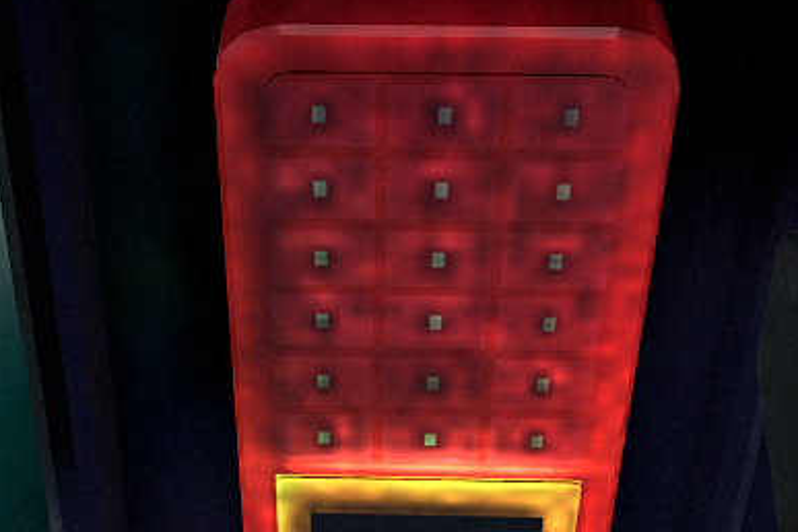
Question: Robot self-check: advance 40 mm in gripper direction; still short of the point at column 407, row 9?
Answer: yes

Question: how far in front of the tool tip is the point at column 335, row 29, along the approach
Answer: 50 mm

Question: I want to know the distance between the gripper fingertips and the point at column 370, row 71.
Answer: 51 mm

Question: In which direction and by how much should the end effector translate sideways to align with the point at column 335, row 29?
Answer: 4 mm left

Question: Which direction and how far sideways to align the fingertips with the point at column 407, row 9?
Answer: 4 mm right

